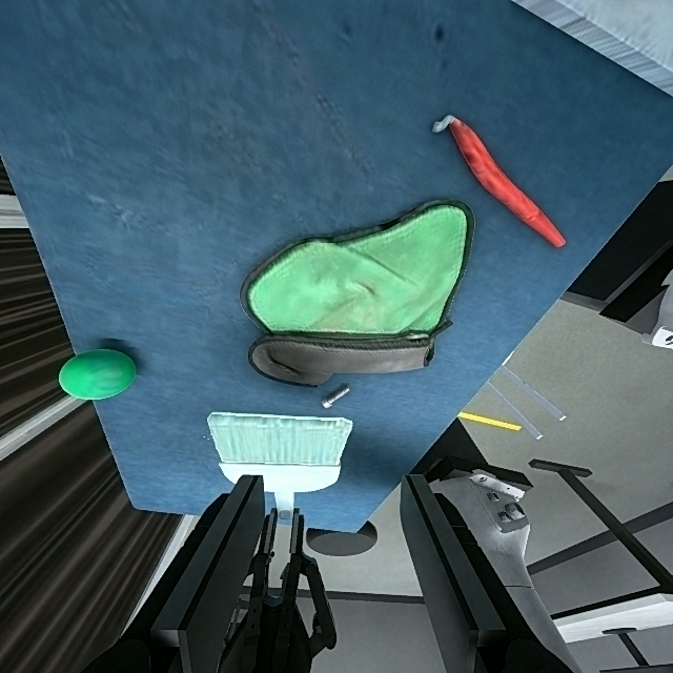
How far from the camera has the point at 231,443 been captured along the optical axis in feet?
0.585

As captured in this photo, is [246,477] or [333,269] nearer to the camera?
[246,477]

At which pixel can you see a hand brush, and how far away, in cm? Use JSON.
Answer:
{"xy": [243, 436], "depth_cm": 17.4}

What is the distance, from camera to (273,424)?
0.168m

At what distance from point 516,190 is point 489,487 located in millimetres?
517

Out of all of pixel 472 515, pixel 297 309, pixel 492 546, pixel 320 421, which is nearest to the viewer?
pixel 320 421

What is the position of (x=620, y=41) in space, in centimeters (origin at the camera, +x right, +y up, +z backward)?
(20.5, 21.2, -14.3)

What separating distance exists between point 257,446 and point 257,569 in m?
0.152

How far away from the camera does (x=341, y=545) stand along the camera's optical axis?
78.2cm

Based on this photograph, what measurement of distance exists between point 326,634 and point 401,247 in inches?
15.24

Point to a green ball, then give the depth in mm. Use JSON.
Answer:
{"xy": [109, 366], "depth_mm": 243}

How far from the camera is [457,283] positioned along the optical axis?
22.9 centimetres

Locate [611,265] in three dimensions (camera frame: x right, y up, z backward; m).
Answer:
(0.355, 0.092, -0.257)

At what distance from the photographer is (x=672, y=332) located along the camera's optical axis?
24.0 centimetres

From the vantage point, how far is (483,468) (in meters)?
0.412

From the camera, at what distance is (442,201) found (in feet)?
0.629

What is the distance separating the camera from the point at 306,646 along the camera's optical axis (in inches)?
7.40

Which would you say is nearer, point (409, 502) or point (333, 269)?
point (409, 502)

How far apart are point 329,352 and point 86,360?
11.24 inches
